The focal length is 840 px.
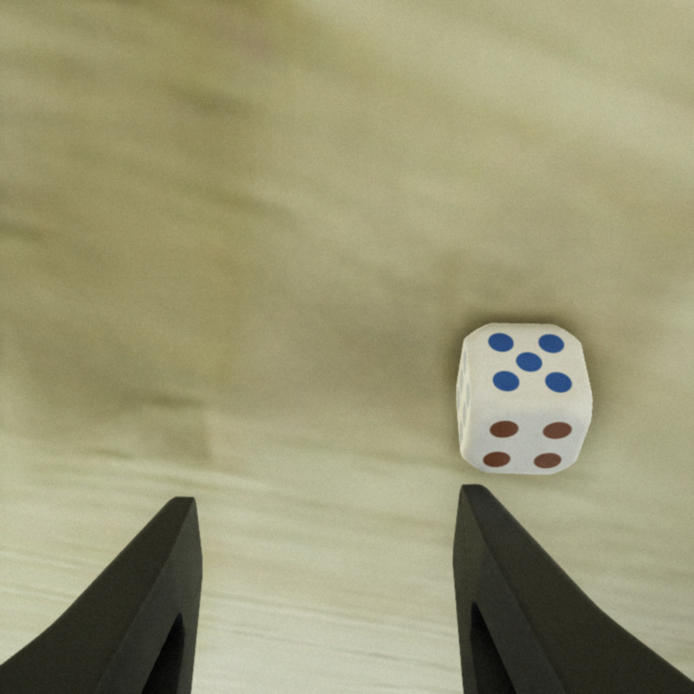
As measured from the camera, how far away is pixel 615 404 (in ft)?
0.37

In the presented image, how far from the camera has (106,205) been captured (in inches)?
3.57

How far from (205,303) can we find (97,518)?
0.06m

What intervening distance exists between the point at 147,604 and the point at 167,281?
0.04 meters

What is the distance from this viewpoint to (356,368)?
11.0 cm

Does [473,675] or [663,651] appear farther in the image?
[663,651]

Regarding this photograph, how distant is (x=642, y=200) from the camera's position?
0.288 ft

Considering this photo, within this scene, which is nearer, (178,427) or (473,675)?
(473,675)

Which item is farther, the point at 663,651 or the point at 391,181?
the point at 663,651

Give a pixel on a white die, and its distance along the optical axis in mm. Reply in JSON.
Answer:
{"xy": [517, 383], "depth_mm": 95}

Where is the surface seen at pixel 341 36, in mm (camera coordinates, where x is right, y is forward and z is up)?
(-1, 75, 28)

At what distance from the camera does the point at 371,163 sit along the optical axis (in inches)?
3.36

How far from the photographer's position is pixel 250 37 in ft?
0.25

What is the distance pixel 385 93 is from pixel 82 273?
4.2cm

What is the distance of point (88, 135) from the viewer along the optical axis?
8.4cm

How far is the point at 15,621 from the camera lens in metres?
0.17

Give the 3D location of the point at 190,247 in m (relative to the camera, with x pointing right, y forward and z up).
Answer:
(-0.018, 0.095, 0.011)

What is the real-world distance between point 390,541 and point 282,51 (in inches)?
3.60
